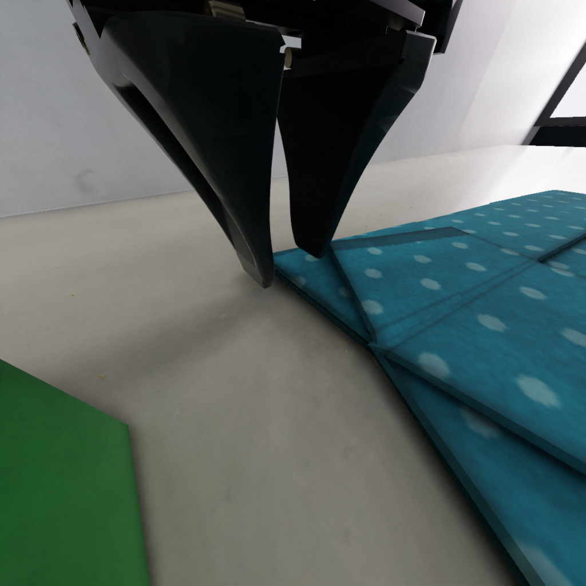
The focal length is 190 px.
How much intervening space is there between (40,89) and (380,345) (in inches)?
14.21

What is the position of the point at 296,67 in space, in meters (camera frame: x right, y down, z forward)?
(0.001, -0.076, 0.063)

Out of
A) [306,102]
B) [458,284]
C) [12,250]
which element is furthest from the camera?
[12,250]

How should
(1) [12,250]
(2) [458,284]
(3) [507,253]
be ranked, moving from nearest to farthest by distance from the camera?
(2) [458,284] < (3) [507,253] < (1) [12,250]

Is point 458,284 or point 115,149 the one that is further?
point 115,149

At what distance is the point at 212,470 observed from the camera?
0.050m

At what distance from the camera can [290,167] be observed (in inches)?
3.40

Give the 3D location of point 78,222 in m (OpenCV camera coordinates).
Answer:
(-0.215, -0.070, 0.187)

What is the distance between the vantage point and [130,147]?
23.1 centimetres

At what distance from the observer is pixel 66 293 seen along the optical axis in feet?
0.344

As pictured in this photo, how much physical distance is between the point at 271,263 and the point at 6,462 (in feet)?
0.221

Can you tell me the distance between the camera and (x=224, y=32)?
2.5cm

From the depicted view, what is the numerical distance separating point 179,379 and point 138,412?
1.4 centimetres

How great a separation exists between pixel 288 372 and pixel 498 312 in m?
0.086

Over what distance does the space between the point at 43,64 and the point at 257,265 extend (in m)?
0.312

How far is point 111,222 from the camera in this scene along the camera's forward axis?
0.188 meters

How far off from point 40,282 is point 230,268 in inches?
4.41

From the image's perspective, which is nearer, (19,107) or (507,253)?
(507,253)

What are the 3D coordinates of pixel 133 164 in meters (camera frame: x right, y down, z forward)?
(-0.205, -0.165, 0.240)

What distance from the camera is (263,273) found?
0.076 metres

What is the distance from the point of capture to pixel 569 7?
0.821 meters

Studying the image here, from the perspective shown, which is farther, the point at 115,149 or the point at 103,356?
the point at 115,149

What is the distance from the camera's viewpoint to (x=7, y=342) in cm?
8.0
